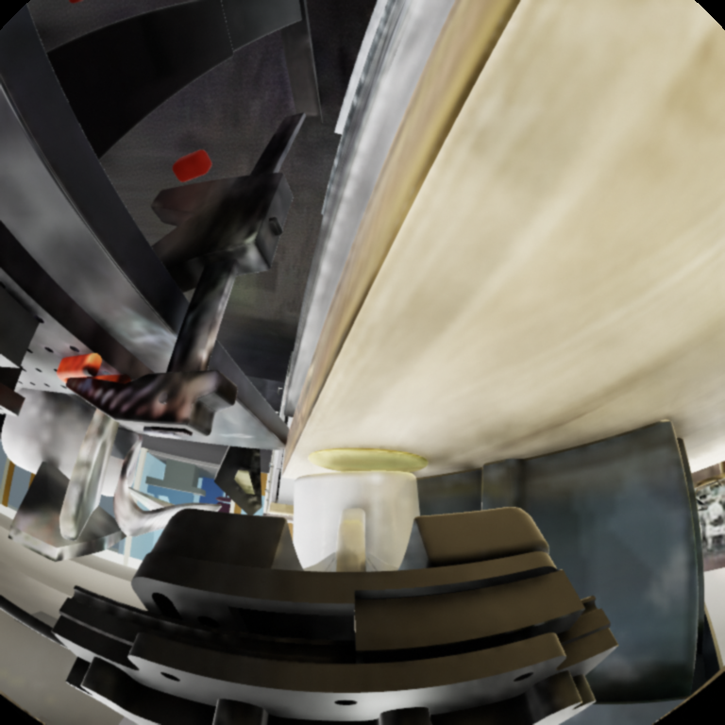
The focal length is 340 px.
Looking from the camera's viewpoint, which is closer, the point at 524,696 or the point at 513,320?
the point at 524,696

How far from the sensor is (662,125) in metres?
0.025

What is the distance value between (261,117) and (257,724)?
1.040m

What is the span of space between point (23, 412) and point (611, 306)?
36.3 centimetres

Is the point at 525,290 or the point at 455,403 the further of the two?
the point at 455,403

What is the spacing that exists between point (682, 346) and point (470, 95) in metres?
0.099

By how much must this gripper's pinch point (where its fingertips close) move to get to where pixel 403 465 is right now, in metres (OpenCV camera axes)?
(0.031, -0.030, 0.058)

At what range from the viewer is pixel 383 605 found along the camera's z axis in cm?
3.3

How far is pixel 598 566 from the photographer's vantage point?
0.123 metres

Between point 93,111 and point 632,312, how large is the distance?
10.08 inches

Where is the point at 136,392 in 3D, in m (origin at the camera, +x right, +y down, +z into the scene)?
(-0.087, 0.011, 0.110)

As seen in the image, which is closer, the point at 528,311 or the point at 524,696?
the point at 524,696

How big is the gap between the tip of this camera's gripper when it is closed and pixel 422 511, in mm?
104

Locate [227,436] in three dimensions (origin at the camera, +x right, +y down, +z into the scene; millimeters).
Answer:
(-122, 67, 284)

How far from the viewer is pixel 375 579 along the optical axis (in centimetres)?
3.6

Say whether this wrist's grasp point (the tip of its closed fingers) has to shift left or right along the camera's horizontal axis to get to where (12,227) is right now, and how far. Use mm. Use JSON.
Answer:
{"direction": "left", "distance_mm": 117}

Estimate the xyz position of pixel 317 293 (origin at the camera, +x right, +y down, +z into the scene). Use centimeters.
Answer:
(-2.0, -3.0, 14.6)

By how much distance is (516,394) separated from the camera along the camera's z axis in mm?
105

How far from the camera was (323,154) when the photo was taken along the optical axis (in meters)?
0.846

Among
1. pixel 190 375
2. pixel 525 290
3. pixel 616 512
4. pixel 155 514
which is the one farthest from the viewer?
pixel 155 514

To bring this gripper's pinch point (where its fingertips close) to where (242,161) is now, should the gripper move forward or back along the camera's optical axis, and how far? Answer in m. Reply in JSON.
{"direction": "forward", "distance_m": 0.717}

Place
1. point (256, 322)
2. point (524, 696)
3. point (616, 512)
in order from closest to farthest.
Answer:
point (524, 696)
point (616, 512)
point (256, 322)

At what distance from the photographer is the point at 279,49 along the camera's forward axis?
0.557 meters

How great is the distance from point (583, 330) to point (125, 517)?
22.3 centimetres

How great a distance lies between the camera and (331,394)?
0.112 meters

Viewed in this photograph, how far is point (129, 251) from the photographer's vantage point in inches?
3.75
